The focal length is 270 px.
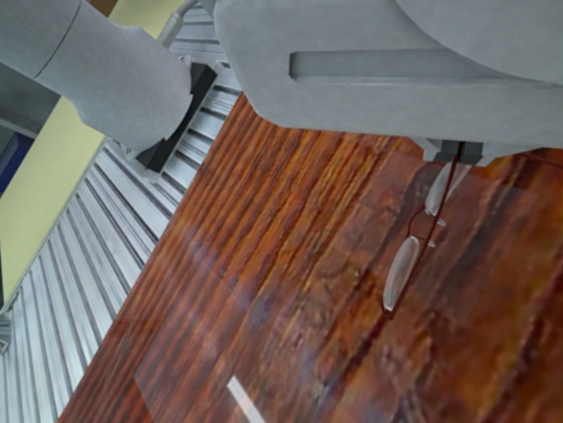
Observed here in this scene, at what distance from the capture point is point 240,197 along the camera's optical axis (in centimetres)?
32.0

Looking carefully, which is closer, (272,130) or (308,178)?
(308,178)

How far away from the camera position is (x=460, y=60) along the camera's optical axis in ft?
0.252

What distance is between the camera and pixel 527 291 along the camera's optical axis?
0.157 meters

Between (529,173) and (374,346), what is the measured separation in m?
0.156

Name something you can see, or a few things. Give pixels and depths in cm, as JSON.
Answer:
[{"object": "glasses", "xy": [400, 262], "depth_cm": 17.5}]

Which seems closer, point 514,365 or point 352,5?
point 352,5

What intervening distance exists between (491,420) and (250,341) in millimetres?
178

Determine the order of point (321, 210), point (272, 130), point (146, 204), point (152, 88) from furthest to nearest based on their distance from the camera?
point (146, 204)
point (152, 88)
point (272, 130)
point (321, 210)

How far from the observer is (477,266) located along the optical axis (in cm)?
17.4

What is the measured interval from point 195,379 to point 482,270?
268mm

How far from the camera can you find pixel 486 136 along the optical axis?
10.4 centimetres

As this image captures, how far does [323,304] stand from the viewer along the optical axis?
224mm

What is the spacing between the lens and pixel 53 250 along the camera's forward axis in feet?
1.924

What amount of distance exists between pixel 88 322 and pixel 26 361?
199 mm

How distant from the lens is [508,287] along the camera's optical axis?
162 millimetres

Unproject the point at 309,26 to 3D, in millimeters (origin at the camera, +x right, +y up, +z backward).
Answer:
(8, 51, -75)

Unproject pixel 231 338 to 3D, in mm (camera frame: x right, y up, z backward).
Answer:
(-47, -121, -264)
